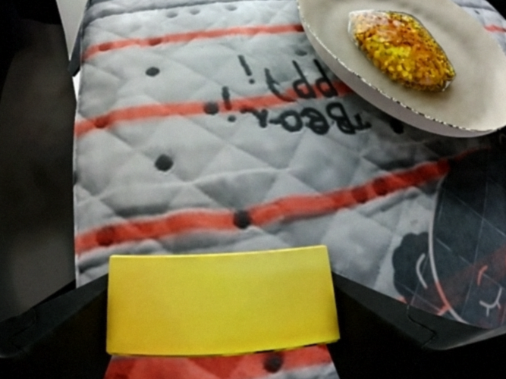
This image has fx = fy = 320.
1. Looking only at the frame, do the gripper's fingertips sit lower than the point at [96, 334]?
No.
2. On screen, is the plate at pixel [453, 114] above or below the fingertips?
Above.
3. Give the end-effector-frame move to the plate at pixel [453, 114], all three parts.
0.170 meters right, then 0.055 meters up, then 0.100 meters forward.
